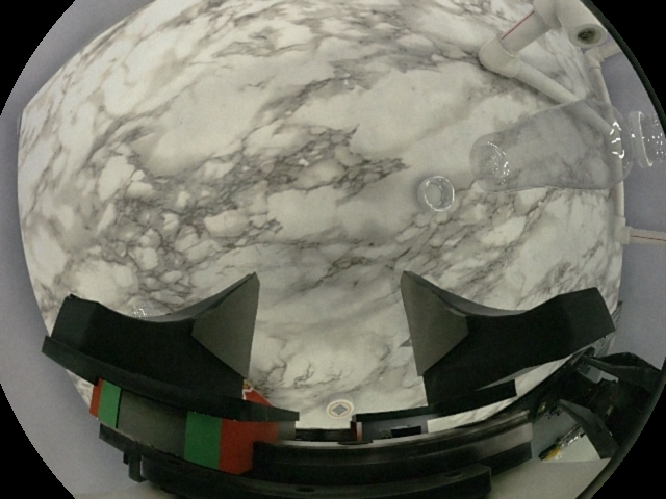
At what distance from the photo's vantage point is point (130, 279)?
7.54 inches

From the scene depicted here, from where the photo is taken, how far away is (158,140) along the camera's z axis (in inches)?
6.96

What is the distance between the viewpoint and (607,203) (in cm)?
24.8

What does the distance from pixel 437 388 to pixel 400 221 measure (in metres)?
0.147

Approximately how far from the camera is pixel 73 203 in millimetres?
170

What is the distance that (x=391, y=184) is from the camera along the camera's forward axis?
20.5 cm

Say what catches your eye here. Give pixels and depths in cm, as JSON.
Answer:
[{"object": "clear bottle", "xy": [574, 134], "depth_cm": 8.4}, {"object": "white bottle cap", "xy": [431, 193], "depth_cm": 20.8}]

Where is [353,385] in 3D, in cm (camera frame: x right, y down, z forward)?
(2.1, 14.1, 23.0)

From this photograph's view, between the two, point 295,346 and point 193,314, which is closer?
point 193,314

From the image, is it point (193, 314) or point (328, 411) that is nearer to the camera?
point (193, 314)

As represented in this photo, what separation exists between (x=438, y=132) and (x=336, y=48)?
128 millimetres

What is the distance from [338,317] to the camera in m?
0.217

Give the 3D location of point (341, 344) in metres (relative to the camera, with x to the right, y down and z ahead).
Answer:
(0.008, 0.090, 0.222)

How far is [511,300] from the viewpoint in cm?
23.9

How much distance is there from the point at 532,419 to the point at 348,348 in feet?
1.513

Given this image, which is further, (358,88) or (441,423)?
(441,423)

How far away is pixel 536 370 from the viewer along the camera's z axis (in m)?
0.270

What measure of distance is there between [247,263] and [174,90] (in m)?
0.188
